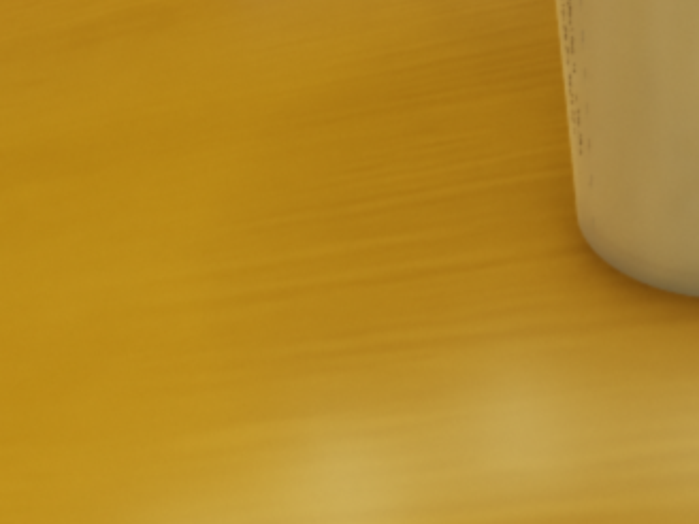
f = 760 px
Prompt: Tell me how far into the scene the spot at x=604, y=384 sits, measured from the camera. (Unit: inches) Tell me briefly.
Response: 7.0 in from the camera.

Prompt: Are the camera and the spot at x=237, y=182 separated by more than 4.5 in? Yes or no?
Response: Yes

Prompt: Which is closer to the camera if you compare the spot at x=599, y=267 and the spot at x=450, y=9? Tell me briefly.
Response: Looks like the spot at x=599, y=267.

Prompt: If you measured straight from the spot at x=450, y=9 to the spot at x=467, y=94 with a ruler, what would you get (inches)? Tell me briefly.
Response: roughly 2.4 in

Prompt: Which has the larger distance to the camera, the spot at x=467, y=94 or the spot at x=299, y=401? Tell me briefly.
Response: The spot at x=467, y=94 sits farther back.

